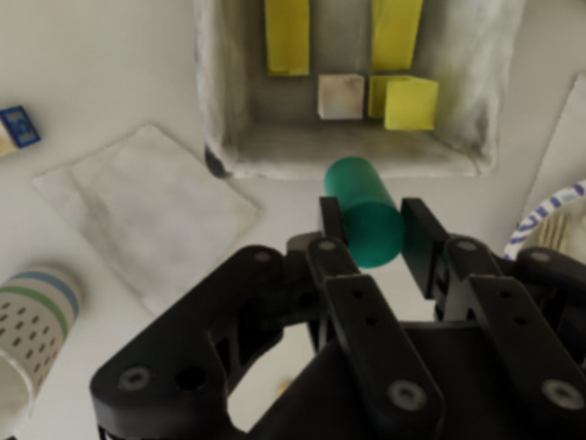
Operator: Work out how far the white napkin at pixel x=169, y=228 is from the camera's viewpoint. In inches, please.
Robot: About 14.0 in.
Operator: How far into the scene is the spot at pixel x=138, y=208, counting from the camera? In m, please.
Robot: About 0.348 m.
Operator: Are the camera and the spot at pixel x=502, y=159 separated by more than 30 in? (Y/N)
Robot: N.
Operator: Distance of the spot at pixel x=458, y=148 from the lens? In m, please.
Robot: About 0.267 m.
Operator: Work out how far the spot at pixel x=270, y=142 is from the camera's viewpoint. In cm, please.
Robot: About 28.2 cm.
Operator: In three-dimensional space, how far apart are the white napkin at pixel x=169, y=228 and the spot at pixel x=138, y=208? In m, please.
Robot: About 0.029 m.
